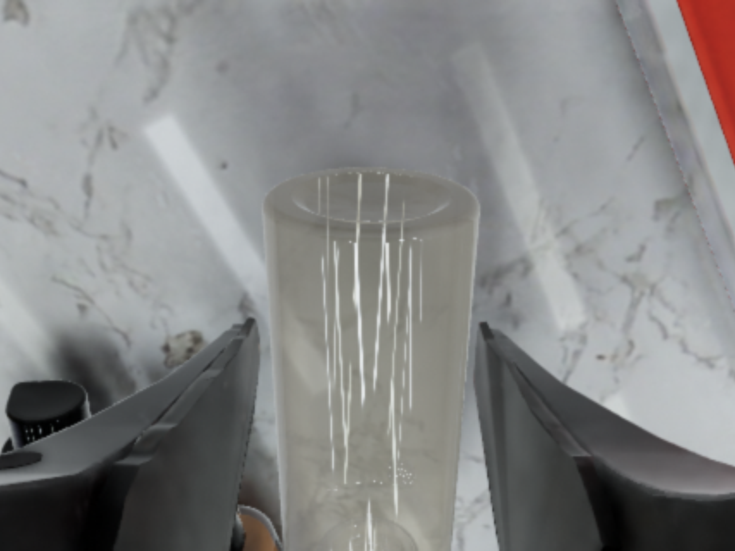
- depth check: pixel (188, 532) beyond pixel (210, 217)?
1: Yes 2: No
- 2
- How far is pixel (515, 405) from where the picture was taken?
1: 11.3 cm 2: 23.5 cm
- 1
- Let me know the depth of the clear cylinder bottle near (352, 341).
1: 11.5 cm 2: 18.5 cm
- 1
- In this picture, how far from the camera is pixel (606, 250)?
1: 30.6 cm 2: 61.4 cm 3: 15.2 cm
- 3
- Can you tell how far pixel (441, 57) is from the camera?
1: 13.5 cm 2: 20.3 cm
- 1
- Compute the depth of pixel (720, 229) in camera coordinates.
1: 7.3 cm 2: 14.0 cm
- 2
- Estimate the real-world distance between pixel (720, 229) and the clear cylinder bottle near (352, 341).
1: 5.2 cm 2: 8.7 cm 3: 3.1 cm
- 2
